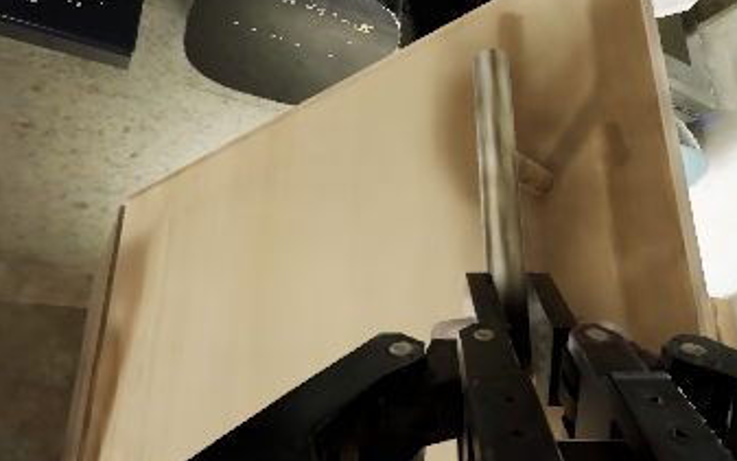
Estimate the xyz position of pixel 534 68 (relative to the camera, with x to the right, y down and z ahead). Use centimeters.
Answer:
(6.5, -6.3, 21.2)

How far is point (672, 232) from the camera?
0.531 feet

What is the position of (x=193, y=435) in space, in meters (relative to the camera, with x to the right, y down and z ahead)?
(-0.093, 0.111, 0.318)

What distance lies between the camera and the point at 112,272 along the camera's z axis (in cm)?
46.5

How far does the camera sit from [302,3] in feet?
2.18

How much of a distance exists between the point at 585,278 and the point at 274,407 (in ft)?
0.39

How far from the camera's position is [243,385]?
0.30 meters

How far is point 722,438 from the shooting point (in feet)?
0.38

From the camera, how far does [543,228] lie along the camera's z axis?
19.3 centimetres

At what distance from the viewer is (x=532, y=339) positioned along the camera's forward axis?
15.3cm

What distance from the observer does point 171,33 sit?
0.85 metres

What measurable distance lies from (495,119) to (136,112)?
0.72m

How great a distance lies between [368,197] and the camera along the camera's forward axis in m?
0.26

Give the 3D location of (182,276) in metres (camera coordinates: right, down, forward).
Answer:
(-0.116, 0.029, 0.370)

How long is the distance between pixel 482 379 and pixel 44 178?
2.451 feet
